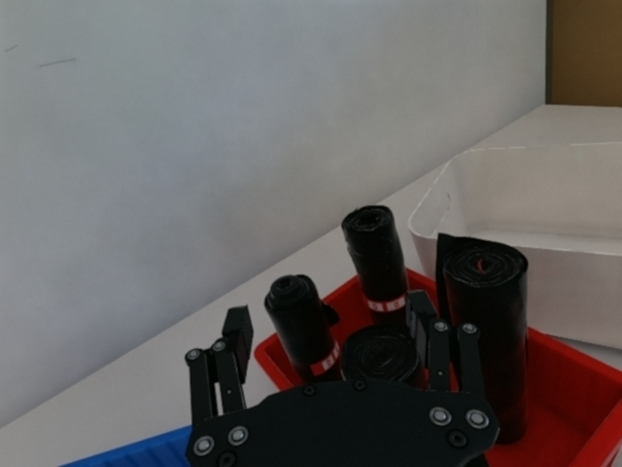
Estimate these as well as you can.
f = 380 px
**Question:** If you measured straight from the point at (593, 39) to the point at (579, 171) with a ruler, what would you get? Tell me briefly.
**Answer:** Estimated: 47.3 centimeters.

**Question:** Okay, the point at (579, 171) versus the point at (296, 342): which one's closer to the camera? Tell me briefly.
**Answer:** The point at (296, 342) sits closer.

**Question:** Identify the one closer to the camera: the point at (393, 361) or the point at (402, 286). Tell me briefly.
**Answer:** Closer: the point at (393, 361)

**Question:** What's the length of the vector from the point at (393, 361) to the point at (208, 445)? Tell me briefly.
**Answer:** 11.7 centimeters or so.

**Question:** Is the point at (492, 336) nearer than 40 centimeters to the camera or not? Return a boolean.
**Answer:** True

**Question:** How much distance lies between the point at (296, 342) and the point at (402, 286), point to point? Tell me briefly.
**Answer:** Roughly 11.1 centimeters.

